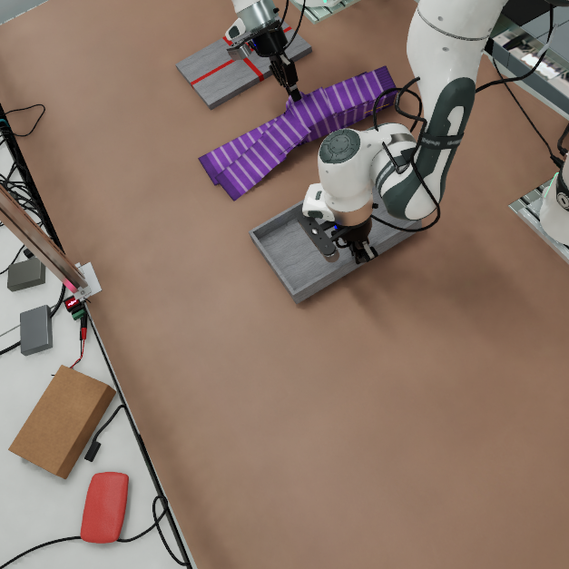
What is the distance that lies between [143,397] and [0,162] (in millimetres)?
913

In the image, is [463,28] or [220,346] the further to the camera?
[220,346]

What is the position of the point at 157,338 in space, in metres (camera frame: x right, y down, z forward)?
(-0.284, 0.119, 1.324)

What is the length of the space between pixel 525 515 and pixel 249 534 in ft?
1.581

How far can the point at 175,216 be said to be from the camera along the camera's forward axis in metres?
1.488

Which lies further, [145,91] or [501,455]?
[145,91]

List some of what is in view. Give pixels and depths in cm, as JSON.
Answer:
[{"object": "red rounded block", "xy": [101, 513], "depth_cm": 113.0}, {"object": "carton", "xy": [72, 409], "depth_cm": 122.8}]

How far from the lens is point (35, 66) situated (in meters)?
1.903

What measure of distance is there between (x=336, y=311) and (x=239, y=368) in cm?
23.9

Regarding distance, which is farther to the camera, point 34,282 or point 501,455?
point 34,282

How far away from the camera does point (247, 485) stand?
3.707 feet

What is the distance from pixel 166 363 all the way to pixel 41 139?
867 millimetres

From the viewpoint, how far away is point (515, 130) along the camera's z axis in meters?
1.430

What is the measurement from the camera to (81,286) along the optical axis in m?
1.411

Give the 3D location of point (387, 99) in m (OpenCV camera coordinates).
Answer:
(0.258, -0.462, 1.492)

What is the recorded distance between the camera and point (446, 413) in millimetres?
1131

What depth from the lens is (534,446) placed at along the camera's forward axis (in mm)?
1076

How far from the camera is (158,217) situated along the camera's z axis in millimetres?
1497
